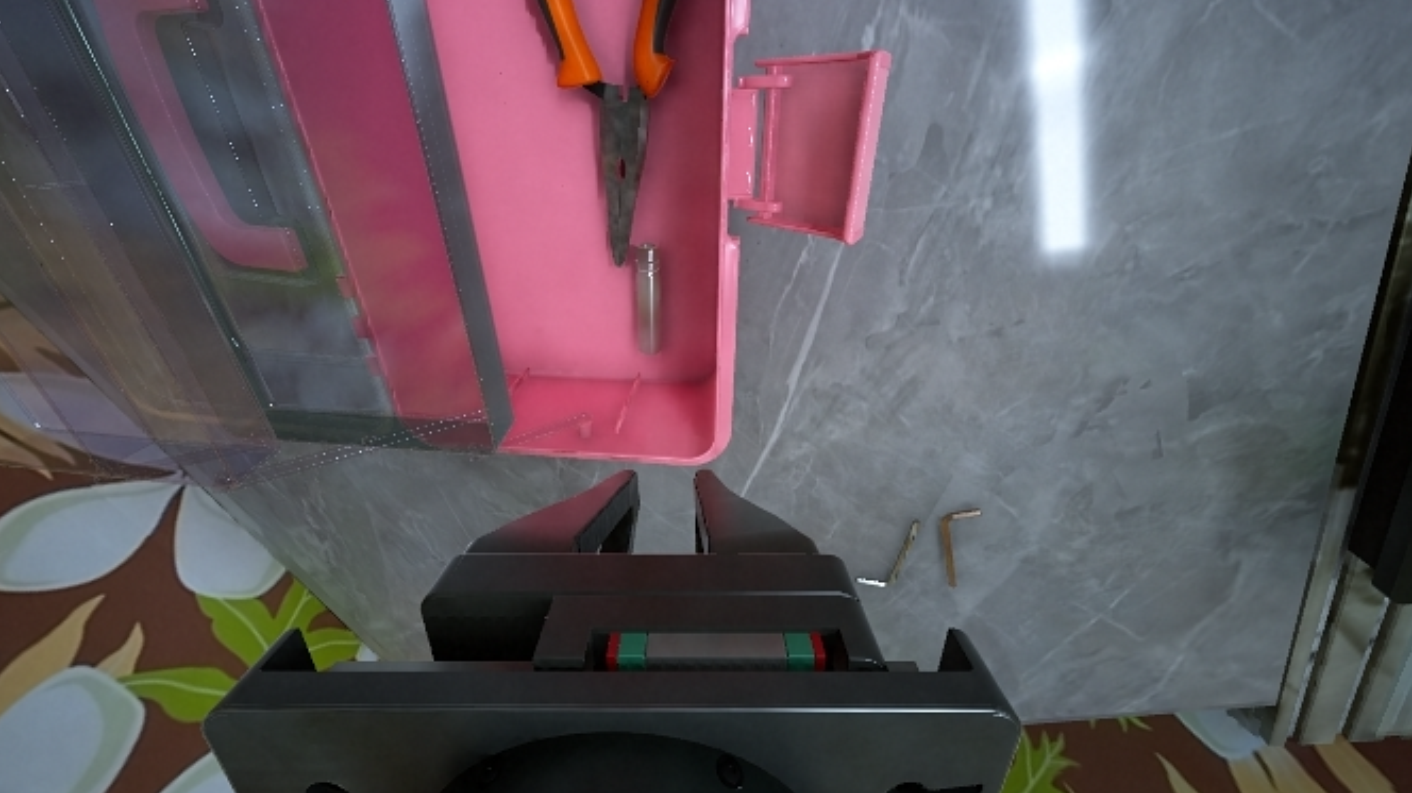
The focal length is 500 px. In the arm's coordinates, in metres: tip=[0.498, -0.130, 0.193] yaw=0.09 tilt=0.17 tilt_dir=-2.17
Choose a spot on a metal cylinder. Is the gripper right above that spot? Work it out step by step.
Metal cylinder: at (645, 292)
Where the gripper would land: (702, 335)
Gap right in the picture ≈ -0.028 m
Gap up in the picture ≈ 0.028 m
Picture right, in the arm's axes = (cos(yaw), sin(yaw)) = (cos(0.09), sin(0.09)) = (0.996, 0.090)
Picture up, in the arm's axes = (-sin(yaw), cos(yaw)) = (-0.090, 0.996)
Move = gap right * picture right + gap up * picture up = -0.028 * (0.996, 0.090) + 0.028 * (-0.090, 0.996) = (-0.030, 0.025) m
Target = tip + move = (0.498, -0.130) + (-0.030, 0.025) = (0.468, -0.105) m
Length of the move = sqrt((-0.030)^2 + 0.025^2) = 0.039 m
Lined up (within 0.02 m)? 0.039 >= 0.02, so no
